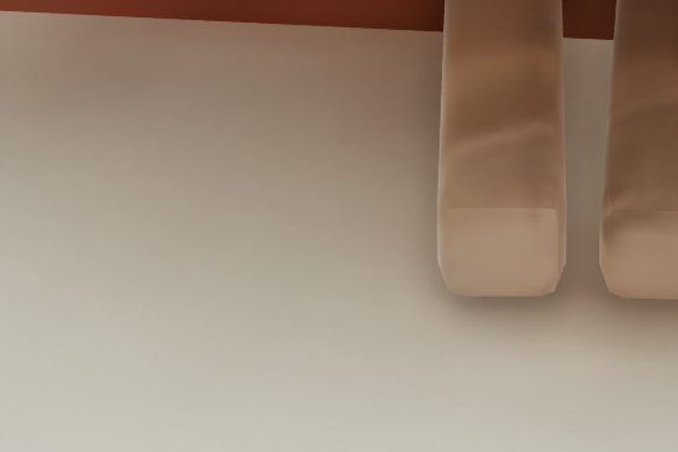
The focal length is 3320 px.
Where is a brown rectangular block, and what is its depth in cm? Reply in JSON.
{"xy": [496, 152], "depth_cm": 47.9}
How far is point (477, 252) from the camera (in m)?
0.472
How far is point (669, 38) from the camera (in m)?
0.505
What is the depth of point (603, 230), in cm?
47.4
